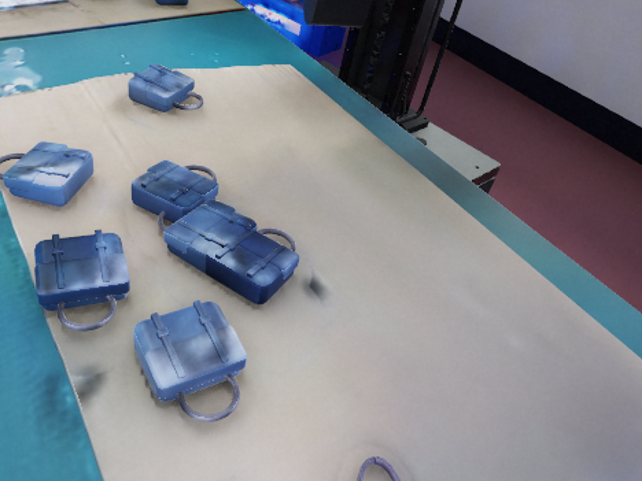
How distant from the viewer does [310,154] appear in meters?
0.40

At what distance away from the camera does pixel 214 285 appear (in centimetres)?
28.3

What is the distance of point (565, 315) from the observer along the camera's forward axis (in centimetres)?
32.1

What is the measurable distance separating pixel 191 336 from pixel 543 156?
2.08 meters

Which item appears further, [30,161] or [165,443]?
[30,161]

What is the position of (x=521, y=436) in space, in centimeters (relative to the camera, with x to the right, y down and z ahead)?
(9.1, 8.9, 25.2)

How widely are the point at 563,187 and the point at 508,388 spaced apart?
1.84m

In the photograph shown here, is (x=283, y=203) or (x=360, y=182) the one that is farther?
(x=360, y=182)

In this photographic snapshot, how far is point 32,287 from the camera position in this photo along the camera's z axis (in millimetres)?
263

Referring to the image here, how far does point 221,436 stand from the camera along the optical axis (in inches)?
8.70

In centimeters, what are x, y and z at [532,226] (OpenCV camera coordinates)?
(64.7, -4.2, 171.0)

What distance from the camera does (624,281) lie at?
5.215 feet

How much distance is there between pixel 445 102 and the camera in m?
2.29

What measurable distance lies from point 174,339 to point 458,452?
0.435 feet

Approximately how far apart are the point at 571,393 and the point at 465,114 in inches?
82.42

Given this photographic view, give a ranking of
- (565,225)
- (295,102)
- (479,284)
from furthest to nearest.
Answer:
(565,225), (295,102), (479,284)

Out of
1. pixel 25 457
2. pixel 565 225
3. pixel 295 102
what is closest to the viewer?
pixel 25 457

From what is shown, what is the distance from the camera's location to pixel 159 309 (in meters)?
0.26

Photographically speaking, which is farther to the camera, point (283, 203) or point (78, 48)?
point (78, 48)

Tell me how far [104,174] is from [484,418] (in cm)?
25.8

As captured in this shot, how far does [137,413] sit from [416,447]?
11.9 centimetres

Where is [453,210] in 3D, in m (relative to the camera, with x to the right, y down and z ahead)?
(0.090, -0.021, 0.380)

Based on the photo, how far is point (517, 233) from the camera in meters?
0.38
